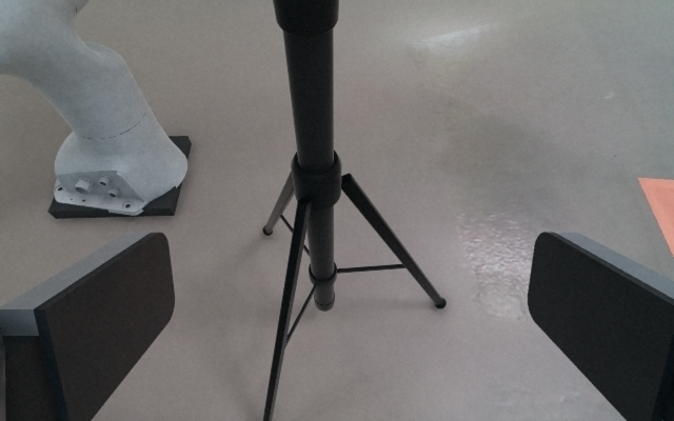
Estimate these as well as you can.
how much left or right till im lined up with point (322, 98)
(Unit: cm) 1.2 centimetres to the left to line up with point (322, 98).
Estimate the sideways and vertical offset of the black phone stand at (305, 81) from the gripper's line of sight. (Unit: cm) It needs 2.0 centimetres to the left and 5.2 centimetres up.
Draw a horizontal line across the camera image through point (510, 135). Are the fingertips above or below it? In the camera image, the fingertips are below point (510, 135).
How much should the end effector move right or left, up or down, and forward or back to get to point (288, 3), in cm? Go 2.5 centimetres to the left, 8.3 centimetres up and 9.8 centimetres forward.
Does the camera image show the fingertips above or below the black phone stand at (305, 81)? In the camera image, the fingertips are below the black phone stand at (305, 81).
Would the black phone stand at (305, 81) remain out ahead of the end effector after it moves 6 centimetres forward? Yes
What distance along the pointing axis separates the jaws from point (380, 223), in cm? Approx. 24.9 centimetres.
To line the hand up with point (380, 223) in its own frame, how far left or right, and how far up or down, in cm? In the gripper's frame, pointing the fingers straight at point (380, 223) calls for a shift of 3.7 centimetres to the right and 6.5 centimetres down.
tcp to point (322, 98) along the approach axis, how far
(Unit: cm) 13.8 centimetres in the pointing direction.
